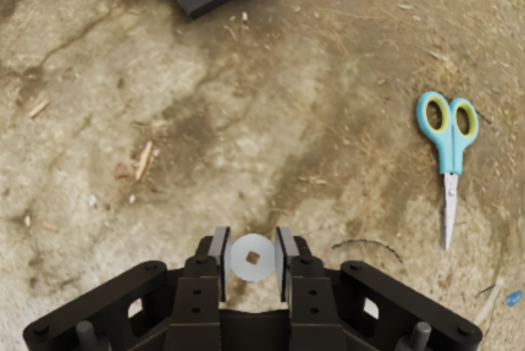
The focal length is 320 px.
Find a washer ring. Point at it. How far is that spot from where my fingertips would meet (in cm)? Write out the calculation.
Where the fingertips would meet: pixel (253, 249), depth: about 15.6 cm
Washer ring: pixel (238, 257), depth: about 16.3 cm
Forward = object depth - fingertip depth = 16.3 - 15.6 = 0.7 cm
Right of the fingertips: about -0.7 cm
Down from the fingertips: about 0.5 cm
Total distance = sqrt(forward^2 + right^2 + down^2) = sqrt(0.7^2 + (-0.7)^2 + 0.5^2) = 1.1 cm
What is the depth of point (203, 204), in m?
0.219
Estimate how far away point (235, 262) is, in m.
0.164
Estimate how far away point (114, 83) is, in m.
0.217
